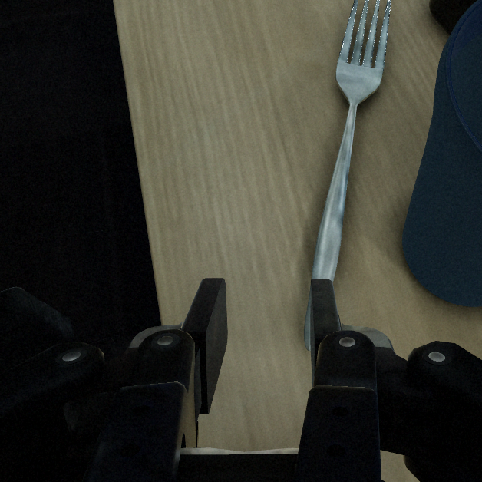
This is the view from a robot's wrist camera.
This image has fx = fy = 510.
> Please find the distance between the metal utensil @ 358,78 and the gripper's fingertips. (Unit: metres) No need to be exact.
0.17
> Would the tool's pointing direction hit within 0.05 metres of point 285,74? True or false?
false
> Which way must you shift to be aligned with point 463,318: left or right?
right
